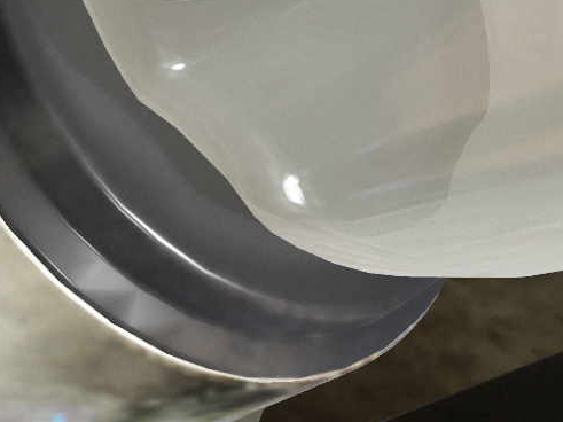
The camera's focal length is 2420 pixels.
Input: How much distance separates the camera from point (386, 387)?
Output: 21.0 in
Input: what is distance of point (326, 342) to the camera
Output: 12.3 in
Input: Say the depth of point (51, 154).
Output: 11.2 in
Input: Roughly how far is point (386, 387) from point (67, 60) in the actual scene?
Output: 10.1 in
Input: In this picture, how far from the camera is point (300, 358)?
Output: 12.2 in
